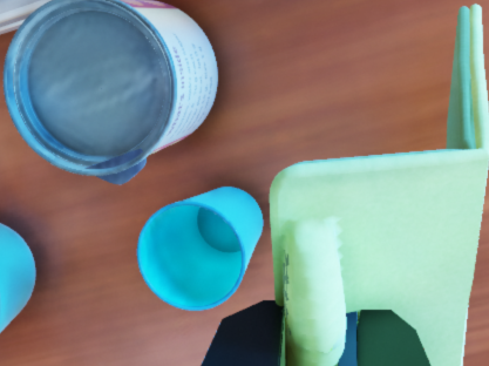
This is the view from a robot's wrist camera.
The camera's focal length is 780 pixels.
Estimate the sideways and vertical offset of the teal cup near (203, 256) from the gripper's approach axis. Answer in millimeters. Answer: left 49 mm; down 101 mm
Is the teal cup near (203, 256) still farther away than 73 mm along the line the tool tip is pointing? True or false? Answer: true
